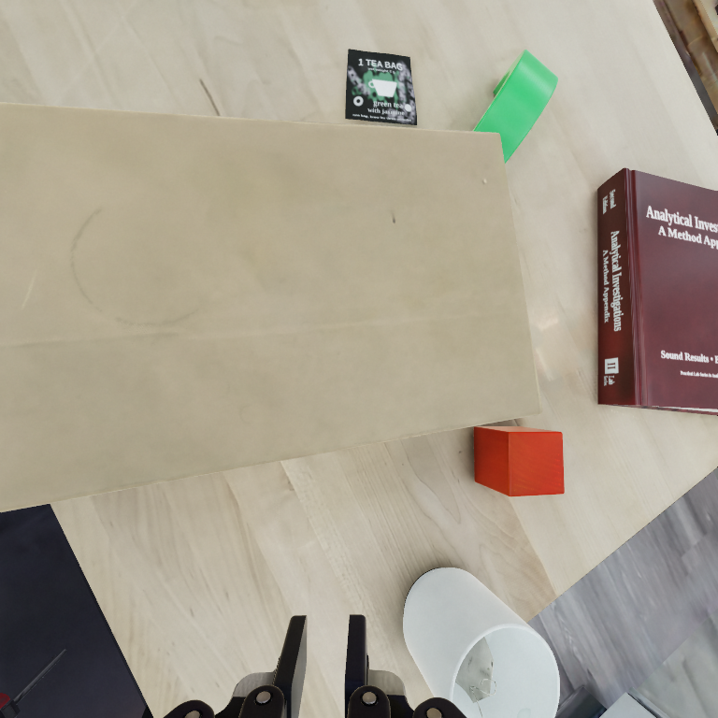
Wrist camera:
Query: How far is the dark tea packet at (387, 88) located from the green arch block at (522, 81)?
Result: 12.2 centimeters
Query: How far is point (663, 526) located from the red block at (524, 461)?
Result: 171.9 centimeters
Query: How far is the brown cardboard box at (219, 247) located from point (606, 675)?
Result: 193.6 centimeters
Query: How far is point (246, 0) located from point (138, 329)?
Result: 34.1 centimeters
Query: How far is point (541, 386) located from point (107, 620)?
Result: 40.5 centimeters
